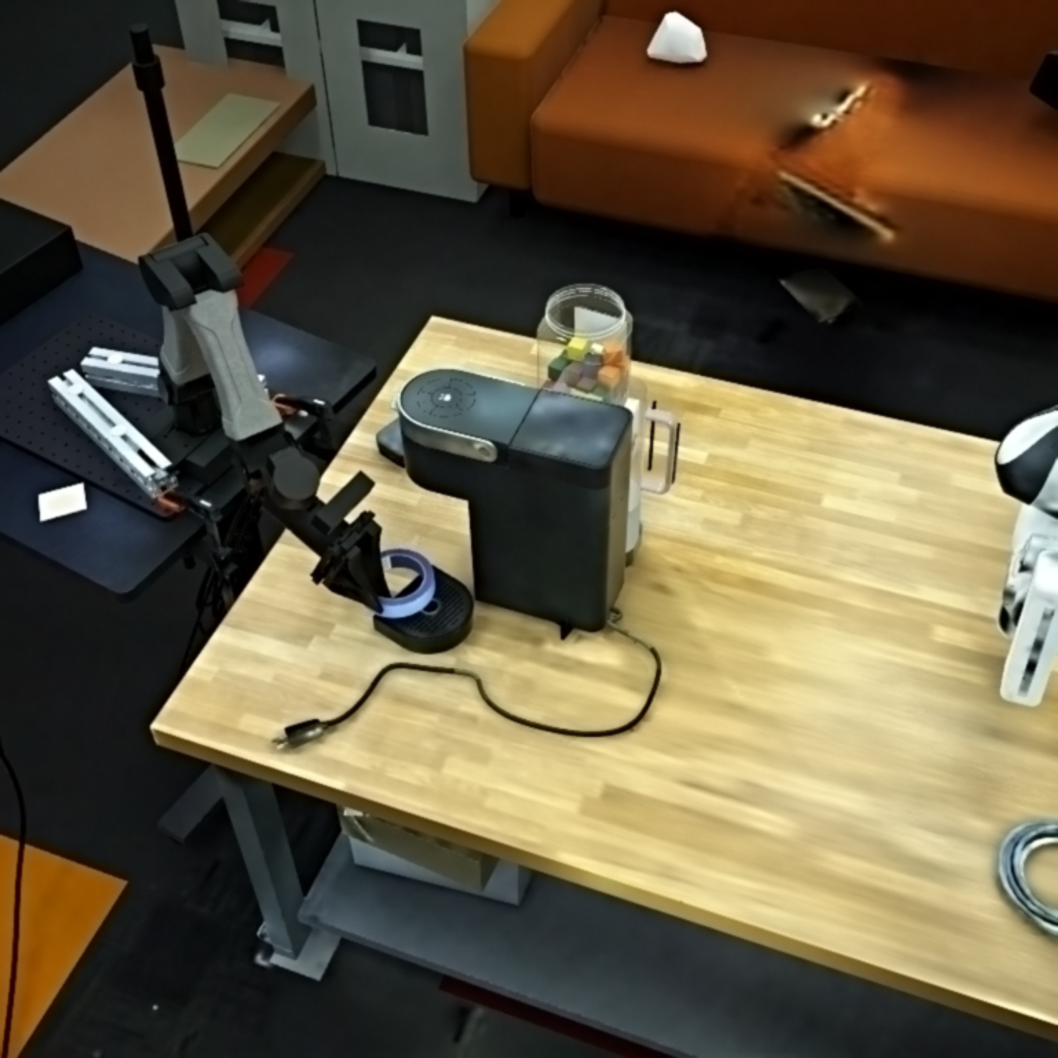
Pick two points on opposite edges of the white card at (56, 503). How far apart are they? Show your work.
Real size ≈ 6.6 cm
Endpoints: (40, 508), (85, 495)
Size in pixels = √((85 - 40)² + (508 - 495)²) = 47 px
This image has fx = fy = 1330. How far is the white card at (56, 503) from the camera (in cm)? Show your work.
Distance from the camera = focal length × real size / size in pixels = 1330 × 6.6 / 47 = 186.8 cm
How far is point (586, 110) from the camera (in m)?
3.34
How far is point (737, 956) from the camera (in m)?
2.12
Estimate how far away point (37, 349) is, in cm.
219.2
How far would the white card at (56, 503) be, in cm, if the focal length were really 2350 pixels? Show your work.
Distance from the camera = focal length × real size / size in pixels = 2350 × 6.6 / 47 = 330.0 cm
